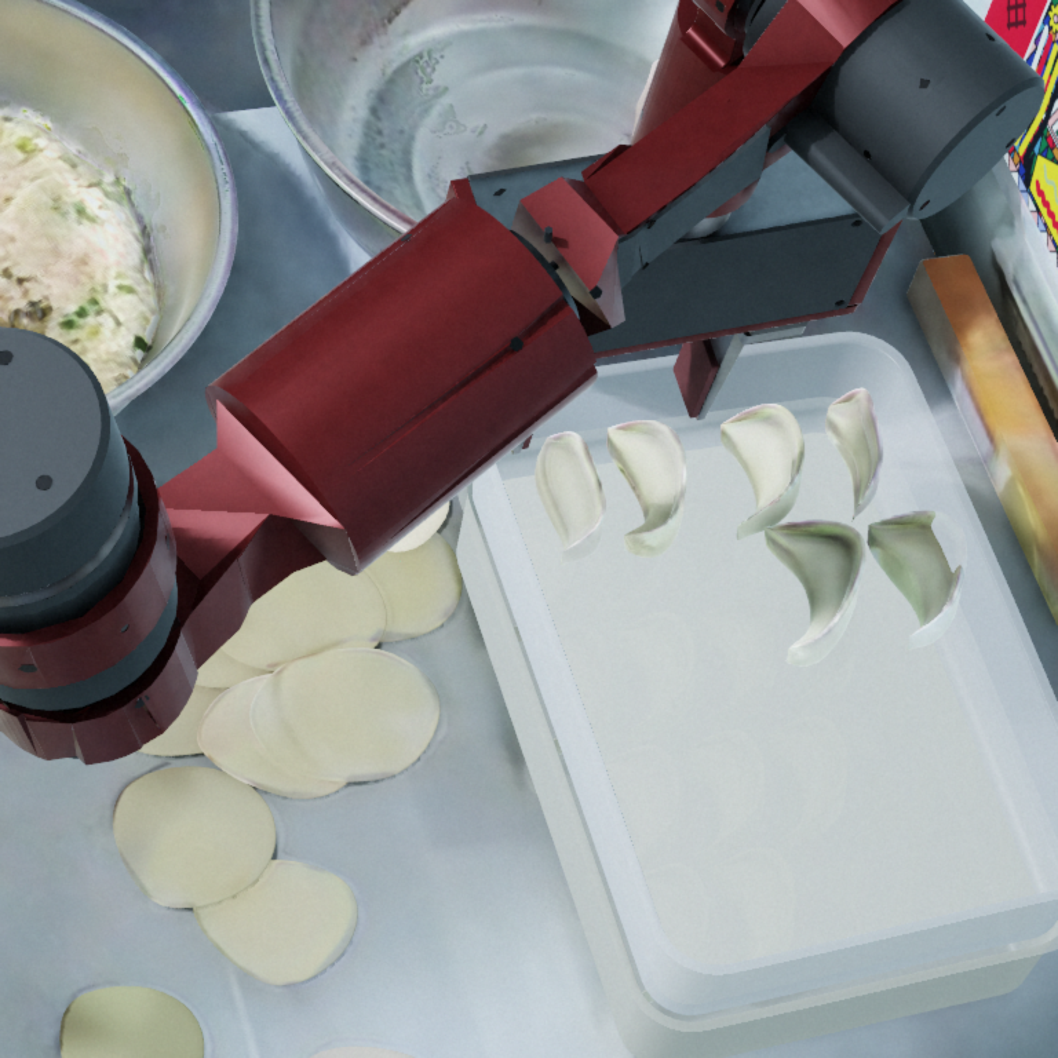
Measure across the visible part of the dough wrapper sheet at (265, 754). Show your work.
Actual size ≈ 5.6 cm
Edge pixels: (222, 692), (296, 798)
Apparent size = sqrt((296 - 222)^2 + (798 - 692)^2) = 129 px
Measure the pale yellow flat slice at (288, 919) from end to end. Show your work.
Actual size ≈ 5.8 cm
Edge pixels: (227, 958), (346, 884)
Apparent size = sqrt((346 - 227)^2 + (958 - 884)^2) = 140 px
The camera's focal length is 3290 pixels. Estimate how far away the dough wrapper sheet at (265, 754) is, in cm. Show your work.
Depth = focal length * actual size / apparent size = 3290 * 5.6 / 129 = 142.8 cm
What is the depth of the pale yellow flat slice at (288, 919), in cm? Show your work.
Depth = focal length * actual size / apparent size = 3290 * 5.8 / 140 = 136.3 cm
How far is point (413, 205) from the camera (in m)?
1.519
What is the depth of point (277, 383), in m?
0.949
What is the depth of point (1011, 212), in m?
1.542
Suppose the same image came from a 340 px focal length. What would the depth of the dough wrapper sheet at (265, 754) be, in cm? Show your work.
Depth = focal length * actual size / apparent size = 340 * 5.6 / 129 = 14.8 cm
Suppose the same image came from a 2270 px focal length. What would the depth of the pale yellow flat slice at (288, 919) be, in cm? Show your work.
Depth = focal length * actual size / apparent size = 2270 * 5.8 / 140 = 94.0 cm
